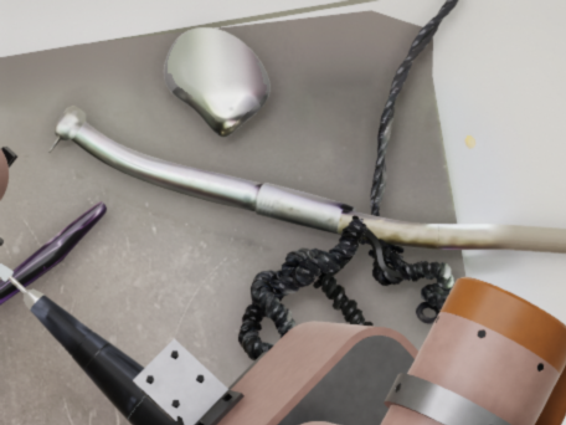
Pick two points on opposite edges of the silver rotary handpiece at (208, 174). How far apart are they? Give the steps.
True size ≈ 15.4 cm
Endpoints: (54, 126), (339, 216)
Size in pixels = sqrt((339 - 54)^2 + (216 - 126)^2) = 299 px
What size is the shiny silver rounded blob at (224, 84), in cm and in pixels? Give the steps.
True size ≈ 5.7 cm
Endpoints: (177, 37), (254, 114)
Size in pixels = sqrt((254 - 177)^2 + (114 - 37)^2) = 109 px
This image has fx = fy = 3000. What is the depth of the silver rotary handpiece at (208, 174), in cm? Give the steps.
Depth = focal length * true size / size in pixels = 3000 * 15.4 / 299 = 154.5 cm
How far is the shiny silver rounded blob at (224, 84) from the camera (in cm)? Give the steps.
Depth = focal length * true size / size in pixels = 3000 * 5.7 / 109 = 156.9 cm
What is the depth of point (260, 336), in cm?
153.0
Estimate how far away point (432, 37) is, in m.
1.573
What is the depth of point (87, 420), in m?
1.512
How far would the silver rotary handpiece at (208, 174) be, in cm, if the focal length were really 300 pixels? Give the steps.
Depth = focal length * true size / size in pixels = 300 * 15.4 / 299 = 15.5 cm
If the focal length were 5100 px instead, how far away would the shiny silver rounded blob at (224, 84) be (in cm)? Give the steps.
Depth = focal length * true size / size in pixels = 5100 * 5.7 / 109 = 266.7 cm
